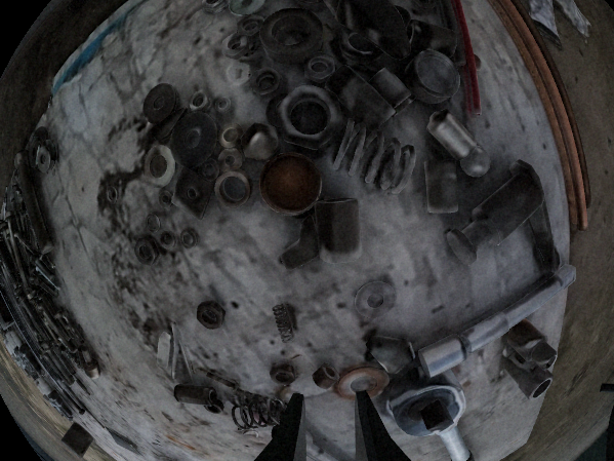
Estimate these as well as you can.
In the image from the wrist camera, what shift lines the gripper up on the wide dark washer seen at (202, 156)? 55 mm left, 112 mm up
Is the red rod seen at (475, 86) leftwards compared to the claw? No
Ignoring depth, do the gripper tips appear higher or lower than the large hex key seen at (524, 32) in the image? Lower
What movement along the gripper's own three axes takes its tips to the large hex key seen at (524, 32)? 105 mm right, 191 mm up, 6 mm forward
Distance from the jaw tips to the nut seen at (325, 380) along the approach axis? ~21 mm
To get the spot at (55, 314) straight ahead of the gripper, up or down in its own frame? Up
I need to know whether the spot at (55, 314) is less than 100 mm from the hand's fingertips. No
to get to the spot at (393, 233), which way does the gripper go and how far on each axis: 28 mm right, 77 mm up, 27 mm forward
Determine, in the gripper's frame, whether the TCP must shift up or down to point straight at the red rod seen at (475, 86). Up
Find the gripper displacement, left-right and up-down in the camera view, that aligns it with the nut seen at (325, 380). 3 mm left, 2 mm up
